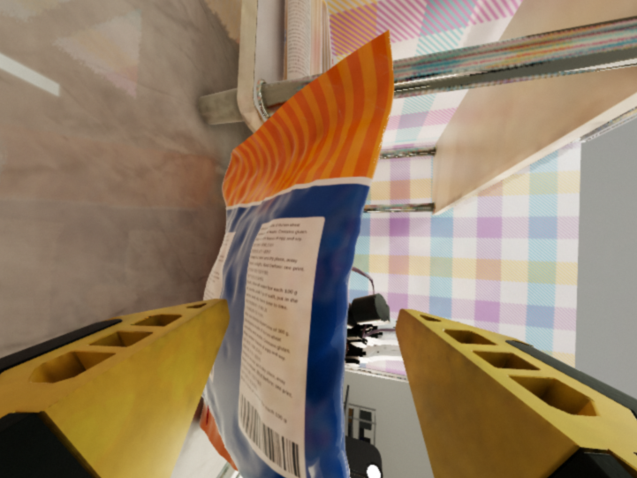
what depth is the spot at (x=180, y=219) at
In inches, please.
Looks like 7 inches.
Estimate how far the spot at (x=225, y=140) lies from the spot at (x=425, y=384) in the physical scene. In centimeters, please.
I get 27 centimeters.
